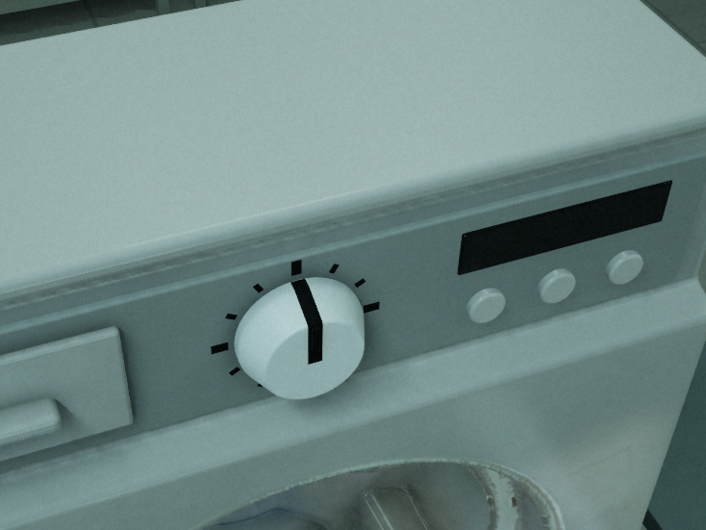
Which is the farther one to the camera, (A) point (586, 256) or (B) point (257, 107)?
(A) point (586, 256)

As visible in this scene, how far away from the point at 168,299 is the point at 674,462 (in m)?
0.803

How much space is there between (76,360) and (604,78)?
228 millimetres

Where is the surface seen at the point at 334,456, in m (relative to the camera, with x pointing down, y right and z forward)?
(0.077, -0.007, 0.463)

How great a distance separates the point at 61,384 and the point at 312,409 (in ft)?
0.344

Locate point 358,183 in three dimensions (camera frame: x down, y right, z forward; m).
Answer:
(-0.028, 0.002, 0.404)

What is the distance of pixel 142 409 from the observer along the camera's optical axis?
423mm

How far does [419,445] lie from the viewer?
0.481 metres

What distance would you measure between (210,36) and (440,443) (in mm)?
193

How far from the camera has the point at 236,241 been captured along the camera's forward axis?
0.389 metres

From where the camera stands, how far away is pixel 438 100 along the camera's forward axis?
1.452 feet

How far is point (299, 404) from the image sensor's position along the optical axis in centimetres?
45.4

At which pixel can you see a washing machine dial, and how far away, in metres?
(324, 348), 0.412 metres

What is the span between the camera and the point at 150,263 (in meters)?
0.380

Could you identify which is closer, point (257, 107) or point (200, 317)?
point (200, 317)

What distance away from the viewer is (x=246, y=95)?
44.2 centimetres

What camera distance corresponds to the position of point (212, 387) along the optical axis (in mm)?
430

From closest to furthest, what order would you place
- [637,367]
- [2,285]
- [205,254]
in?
[2,285] < [205,254] < [637,367]
